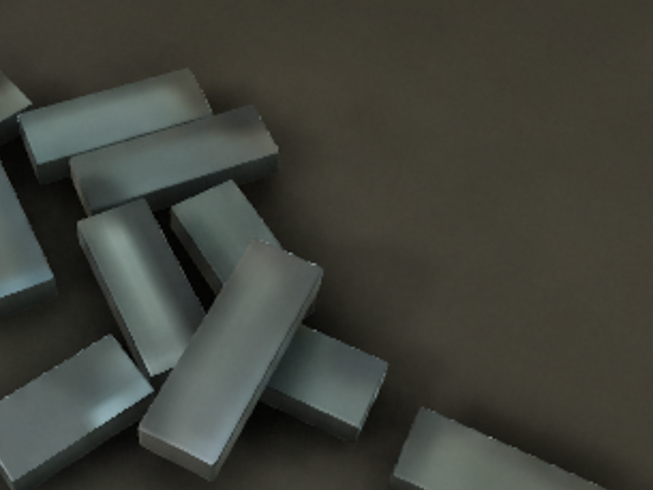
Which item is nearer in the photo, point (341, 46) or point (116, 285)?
point (116, 285)

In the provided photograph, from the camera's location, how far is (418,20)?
0.171 meters

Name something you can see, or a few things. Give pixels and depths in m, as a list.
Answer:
- small grey block (313, 362): 0.130 m

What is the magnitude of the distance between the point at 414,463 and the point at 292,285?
2.4 cm

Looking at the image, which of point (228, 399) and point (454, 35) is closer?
point (228, 399)

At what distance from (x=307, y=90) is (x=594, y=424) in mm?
61

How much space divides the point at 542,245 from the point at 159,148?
5.2 cm

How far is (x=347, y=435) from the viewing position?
0.128m

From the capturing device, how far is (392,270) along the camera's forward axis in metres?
0.145

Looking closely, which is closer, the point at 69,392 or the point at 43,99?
the point at 69,392

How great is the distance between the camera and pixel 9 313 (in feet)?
0.437

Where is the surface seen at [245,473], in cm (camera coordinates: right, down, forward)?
(-0.9, 2.6, 12.7)

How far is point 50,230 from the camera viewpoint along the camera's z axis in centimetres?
14.2

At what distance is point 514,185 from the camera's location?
155 mm

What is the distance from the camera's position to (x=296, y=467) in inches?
5.05

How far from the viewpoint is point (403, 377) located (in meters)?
0.136

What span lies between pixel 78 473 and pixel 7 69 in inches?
2.49

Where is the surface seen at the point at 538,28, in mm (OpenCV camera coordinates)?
(33, -33, 173)
